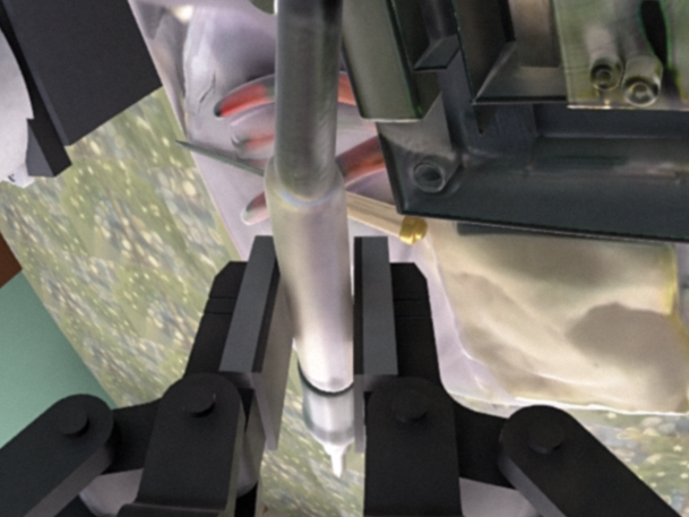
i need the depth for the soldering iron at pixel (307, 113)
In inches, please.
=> From the lens, the soldering iron at pixel (307, 113) is about 2.7 in away.
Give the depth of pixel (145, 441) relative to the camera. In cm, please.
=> In this image, the depth of pixel (145, 441) is roughly 8.1 cm.
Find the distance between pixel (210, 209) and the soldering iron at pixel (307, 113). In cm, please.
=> Taking depth into account, pixel (210, 209) and the soldering iron at pixel (307, 113) are 131.9 cm apart.
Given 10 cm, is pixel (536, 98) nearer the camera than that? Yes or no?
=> No
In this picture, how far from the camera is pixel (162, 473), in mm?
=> Pixel (162, 473) is at a depth of 72 mm.
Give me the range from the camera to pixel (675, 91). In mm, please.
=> Along the camera's viewing axis, pixel (675, 91) is 117 mm out.
